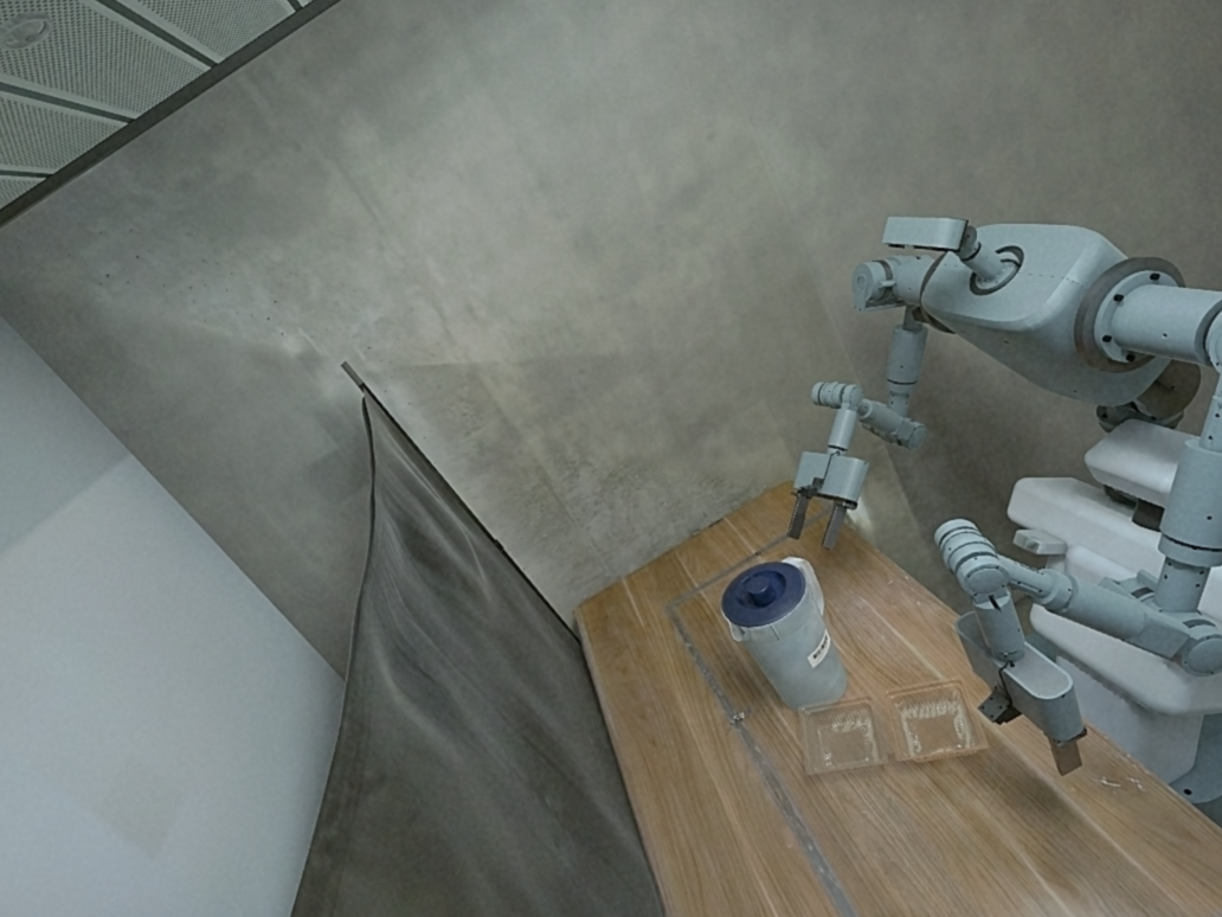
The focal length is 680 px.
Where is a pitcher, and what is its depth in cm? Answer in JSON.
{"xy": [788, 648], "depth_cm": 120.2}
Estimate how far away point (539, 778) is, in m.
0.998
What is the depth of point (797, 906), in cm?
103.9
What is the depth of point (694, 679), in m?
1.519
